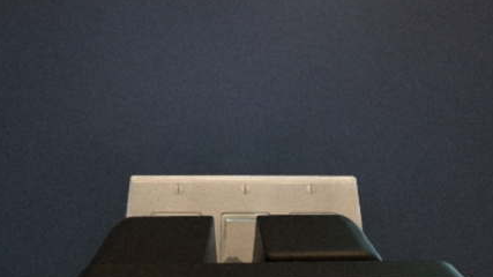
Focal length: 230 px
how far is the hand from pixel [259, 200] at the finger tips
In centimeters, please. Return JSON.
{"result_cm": 4.0}
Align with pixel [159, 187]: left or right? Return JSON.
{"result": "left"}
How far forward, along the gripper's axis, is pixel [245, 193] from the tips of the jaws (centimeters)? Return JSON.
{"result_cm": 2.9}
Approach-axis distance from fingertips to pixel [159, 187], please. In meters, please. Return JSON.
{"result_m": 0.030}
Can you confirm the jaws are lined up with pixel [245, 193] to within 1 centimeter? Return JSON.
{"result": false}
